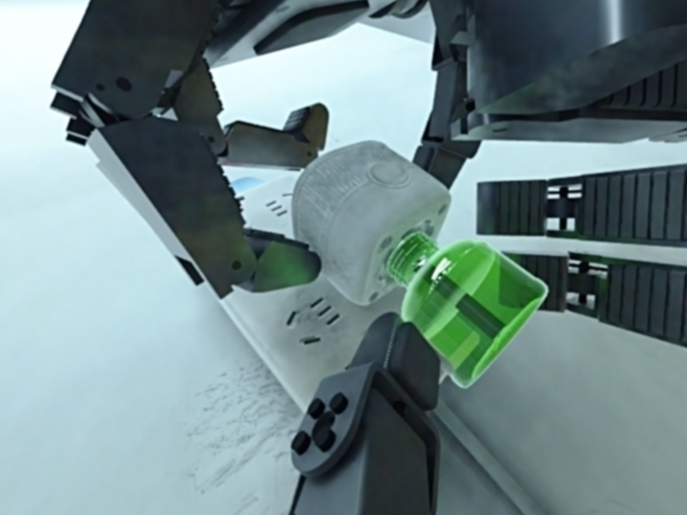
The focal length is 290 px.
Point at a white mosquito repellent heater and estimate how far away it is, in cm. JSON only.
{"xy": [384, 193], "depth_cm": 10.0}
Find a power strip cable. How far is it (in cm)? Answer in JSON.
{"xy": [501, 478], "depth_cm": 11.8}
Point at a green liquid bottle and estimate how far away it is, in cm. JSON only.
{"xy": [459, 283], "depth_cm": 8.7}
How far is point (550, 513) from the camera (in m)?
0.12
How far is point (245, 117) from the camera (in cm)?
37.9
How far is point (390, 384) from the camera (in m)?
0.07
